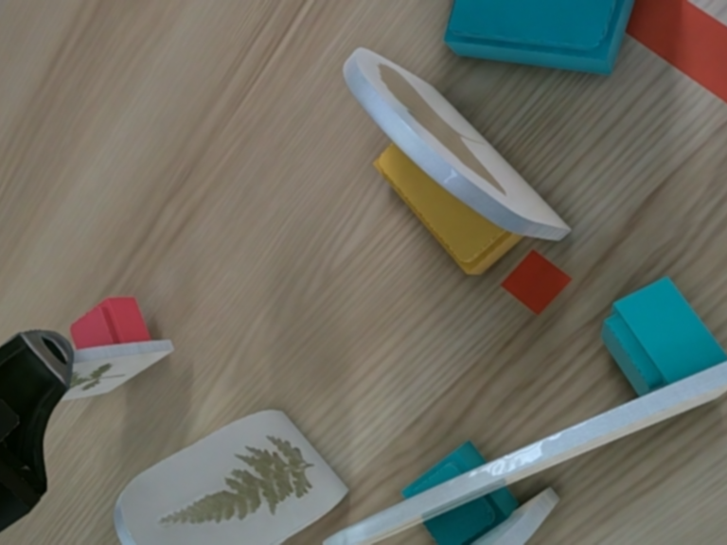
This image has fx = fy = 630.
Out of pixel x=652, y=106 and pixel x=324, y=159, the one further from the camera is pixel x=324, y=159.
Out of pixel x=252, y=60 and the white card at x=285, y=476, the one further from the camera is pixel x=252, y=60.
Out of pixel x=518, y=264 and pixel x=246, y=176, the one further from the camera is pixel x=246, y=176.
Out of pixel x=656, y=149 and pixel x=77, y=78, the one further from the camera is pixel x=77, y=78.
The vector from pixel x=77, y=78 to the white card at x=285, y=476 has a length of 11.0 in.
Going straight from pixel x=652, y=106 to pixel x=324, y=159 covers 5.6 in.
